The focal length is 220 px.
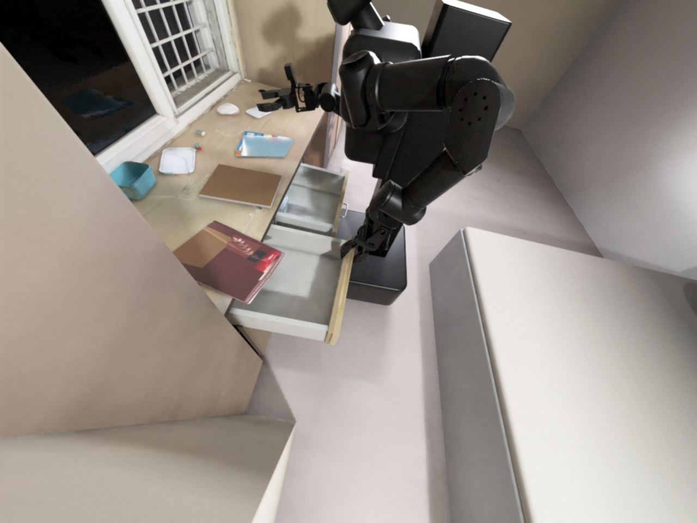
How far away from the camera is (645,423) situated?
90.3 cm

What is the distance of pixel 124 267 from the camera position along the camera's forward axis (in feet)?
0.948

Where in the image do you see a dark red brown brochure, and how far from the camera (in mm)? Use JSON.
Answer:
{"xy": [244, 255], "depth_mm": 749}

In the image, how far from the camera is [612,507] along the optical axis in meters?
0.731

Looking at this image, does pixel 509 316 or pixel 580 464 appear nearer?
pixel 580 464

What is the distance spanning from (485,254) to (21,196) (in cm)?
154.0

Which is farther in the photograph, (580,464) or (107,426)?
(580,464)

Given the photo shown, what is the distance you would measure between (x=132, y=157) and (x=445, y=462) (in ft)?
6.447

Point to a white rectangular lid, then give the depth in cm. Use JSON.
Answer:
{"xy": [169, 162], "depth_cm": 93.2}

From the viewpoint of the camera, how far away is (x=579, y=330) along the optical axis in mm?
1100

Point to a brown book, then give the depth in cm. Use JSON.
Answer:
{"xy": [233, 187], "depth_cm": 90.3}

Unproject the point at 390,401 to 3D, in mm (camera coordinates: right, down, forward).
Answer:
(234, 776, 1221)

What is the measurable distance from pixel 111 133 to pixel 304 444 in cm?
150.8

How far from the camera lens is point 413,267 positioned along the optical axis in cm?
176.4

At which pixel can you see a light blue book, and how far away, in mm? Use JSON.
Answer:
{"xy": [262, 141], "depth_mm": 1118}

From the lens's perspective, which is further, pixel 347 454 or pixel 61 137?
pixel 347 454

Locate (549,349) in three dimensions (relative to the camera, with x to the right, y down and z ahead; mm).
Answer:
(925, 405, 1013)

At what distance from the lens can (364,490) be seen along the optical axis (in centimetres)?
100.7

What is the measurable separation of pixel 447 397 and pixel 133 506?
1.404 m

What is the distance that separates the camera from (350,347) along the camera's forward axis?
52.85 inches

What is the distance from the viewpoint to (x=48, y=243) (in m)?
0.208
